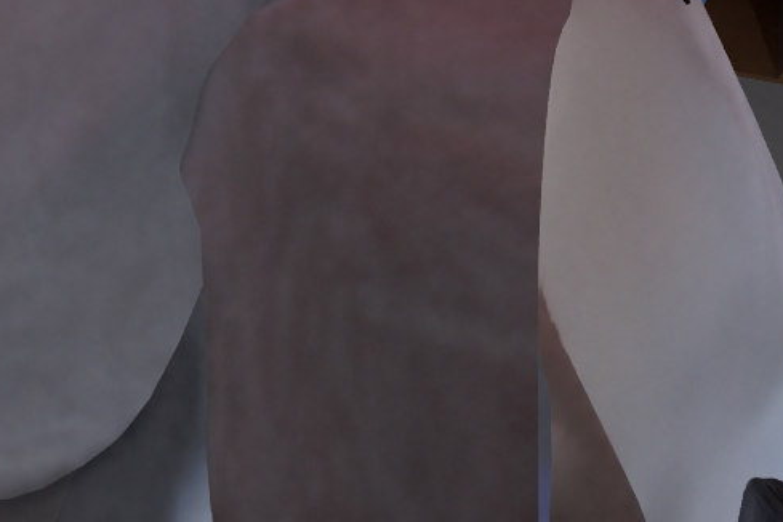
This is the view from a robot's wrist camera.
**is it lined up with the point at 777,308 within 4 cm or not
(yes/no)**
no

**Moving forward 5 cm along where it's aimed, does the hand stay short of the point at 777,308? (yes/no)**
yes

**What's the left-right separation from the fingertips to the point at 644,285? Answer in cm.**
4.0 cm to the right

